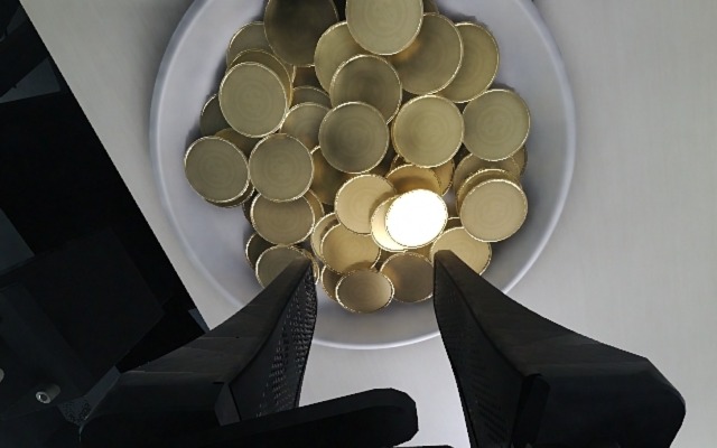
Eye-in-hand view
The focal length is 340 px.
Prompt: 0.02 meters: is the gold coin at pixel (502, 202) wider than that? Return a boolean.
Response: True

Prompt: Could you estimate how far the gold coin at pixel (502, 202) is from the camera, in metres?
Response: 0.169 meters.

